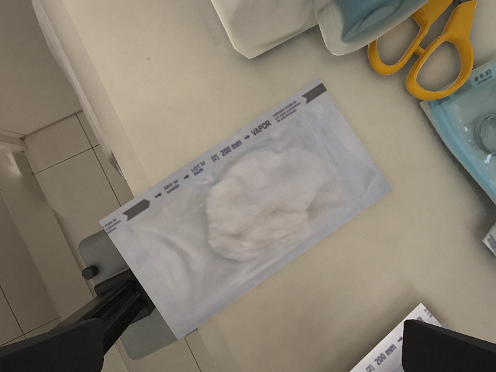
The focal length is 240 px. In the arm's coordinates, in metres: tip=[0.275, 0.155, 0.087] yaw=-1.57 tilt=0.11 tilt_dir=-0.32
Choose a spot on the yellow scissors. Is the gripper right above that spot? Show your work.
Yellow scissors: at (462, 16)
Where the gripper would land: (244, 253)
Gap right in the image: about 0.147 m
Gap up in the image: about 0.161 m
Image right, in the arm's axes = (cos(yaw), sin(yaw)) = (cos(-1.57), sin(-1.57)) = (0.001, -1.000)
Image up, in the arm's axes = (-sin(yaw), cos(yaw)) = (1.000, 0.001)
Move = gap right * image right + gap up * image up = 0.147 * (0.001, -1.000) + 0.161 * (1.000, 0.001) = (0.161, -0.147) m
New position = tip + move = (0.275, 0.155) + (0.161, -0.147) = (0.436, 0.008) m
Length of the move = sqrt(0.161^2 + (-0.147)^2) = 0.218 m
Lined up (within 0.02 m)? 0.218 >= 0.02, so no
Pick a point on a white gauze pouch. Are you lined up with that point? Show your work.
White gauze pouch: at (315, 160)
Where the gripper would land: (244, 253)
Gap right in the image: about 0.048 m
Gap up in the image: about 0.063 m
Image right, in the arm's axes = (cos(yaw), sin(yaw)) = (cos(-1.57), sin(-1.57)) = (0.001, -1.000)
Image up, in the arm's axes = (-sin(yaw), cos(yaw)) = (1.000, 0.001)
Move = gap right * image right + gap up * image up = 0.048 * (0.001, -1.000) + 0.063 * (1.000, 0.001) = (0.063, -0.048) m
New position = tip + move = (0.275, 0.155) + (0.063, -0.048) = (0.338, 0.107) m
Length of the move = sqrt(0.063^2 + (-0.048)^2) = 0.079 m
Lined up (within 0.02 m)? 0.079 >= 0.02, so no
